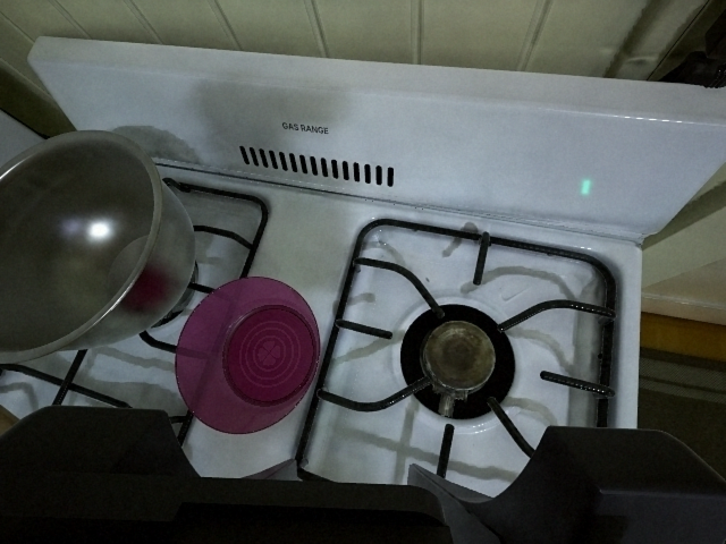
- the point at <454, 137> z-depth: 256 mm
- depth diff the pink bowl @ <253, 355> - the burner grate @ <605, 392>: 72 mm
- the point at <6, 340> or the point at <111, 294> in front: The point at <6, 340>
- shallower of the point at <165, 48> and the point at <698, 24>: The point at <698, 24>
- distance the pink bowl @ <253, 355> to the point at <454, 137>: 255 mm
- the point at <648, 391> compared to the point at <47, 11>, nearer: The point at <47, 11>
